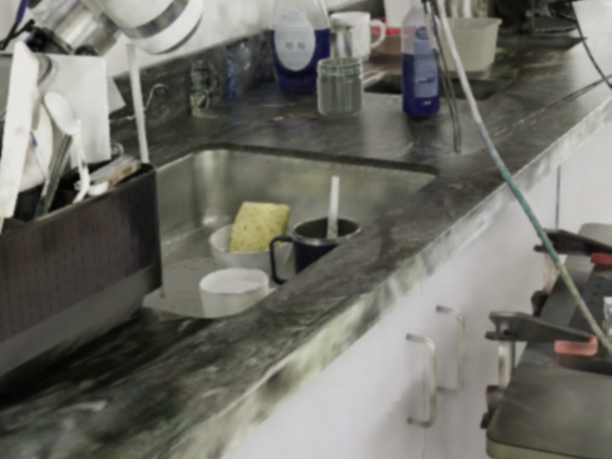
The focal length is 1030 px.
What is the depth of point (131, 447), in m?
0.76
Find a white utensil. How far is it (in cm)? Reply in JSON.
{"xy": [18, 136], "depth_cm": 76.9}
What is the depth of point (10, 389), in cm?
85.1
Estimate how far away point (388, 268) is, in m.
1.04
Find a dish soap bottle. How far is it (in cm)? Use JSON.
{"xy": [307, 26], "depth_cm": 178.5}
